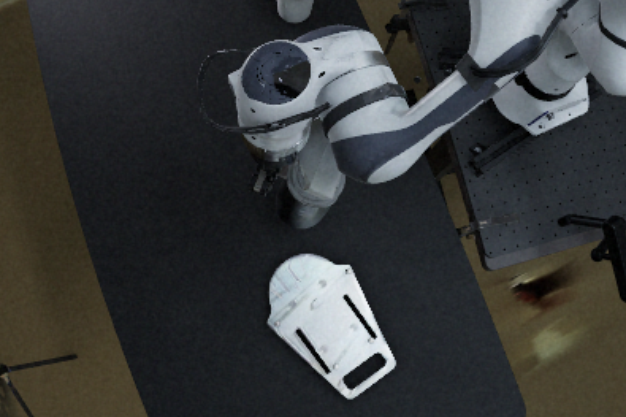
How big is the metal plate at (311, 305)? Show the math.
Actual size ≈ 28.0 cm
Opposite edges: (279, 266), (386, 373)
Size in pixels = √((386 - 279)² + (373 - 266)²) = 151 px
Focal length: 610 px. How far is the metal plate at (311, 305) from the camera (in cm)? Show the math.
Depth = focal length · actual size / size in pixels = 610 · 28.0 / 151 = 113.1 cm
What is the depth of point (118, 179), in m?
1.120
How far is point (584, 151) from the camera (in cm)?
126.7
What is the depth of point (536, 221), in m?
1.225
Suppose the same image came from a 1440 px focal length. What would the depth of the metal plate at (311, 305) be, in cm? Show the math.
Depth = focal length · actual size / size in pixels = 1440 · 28.0 / 151 = 267.0 cm
